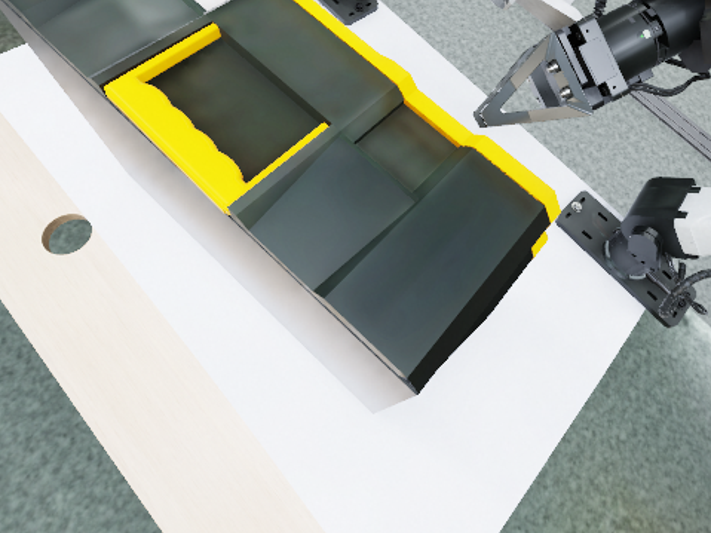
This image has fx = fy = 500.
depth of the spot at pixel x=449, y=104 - 677 millimeters
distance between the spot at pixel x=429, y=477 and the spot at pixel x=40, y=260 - 483 millimeters
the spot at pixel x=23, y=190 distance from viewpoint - 650 millimeters
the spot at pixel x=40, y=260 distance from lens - 628 millimeters
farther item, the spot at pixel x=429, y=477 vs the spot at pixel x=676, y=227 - the spot at pixel x=429, y=477
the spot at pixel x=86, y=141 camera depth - 645 millimeters
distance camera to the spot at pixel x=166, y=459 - 578 millimeters
